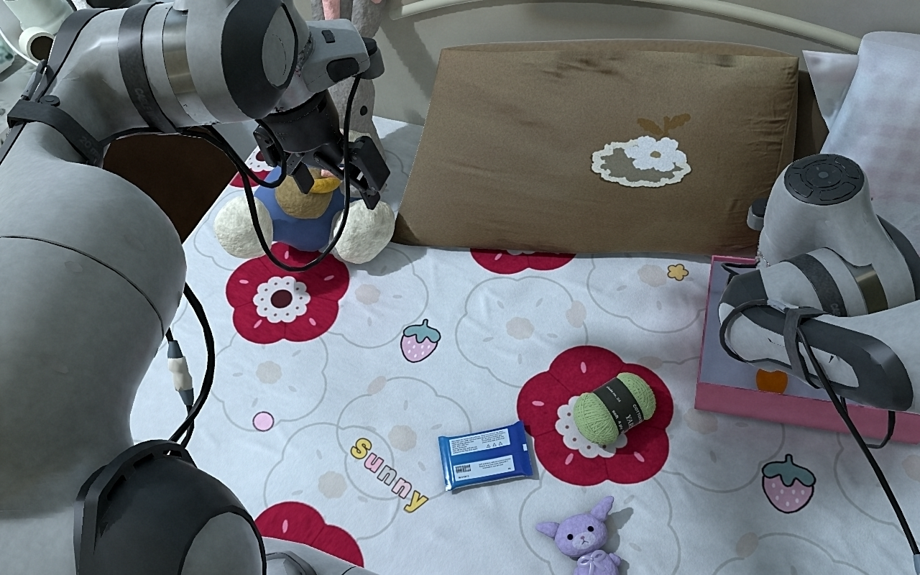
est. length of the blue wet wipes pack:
12.8 centimetres
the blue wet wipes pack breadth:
7.6 centimetres
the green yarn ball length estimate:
11.8 centimetres
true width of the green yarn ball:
7.2 centimetres
